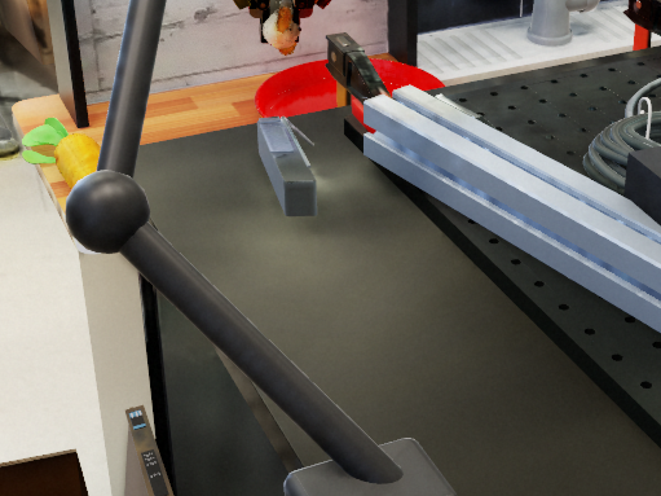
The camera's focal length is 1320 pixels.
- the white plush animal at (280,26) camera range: 1194 mm.
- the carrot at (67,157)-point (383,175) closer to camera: Point (383,175).
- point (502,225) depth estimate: 765 mm.
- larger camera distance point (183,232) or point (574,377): Point (183,232).
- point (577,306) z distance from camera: 710 mm.
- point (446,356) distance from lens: 695 mm.
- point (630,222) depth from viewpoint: 711 mm.
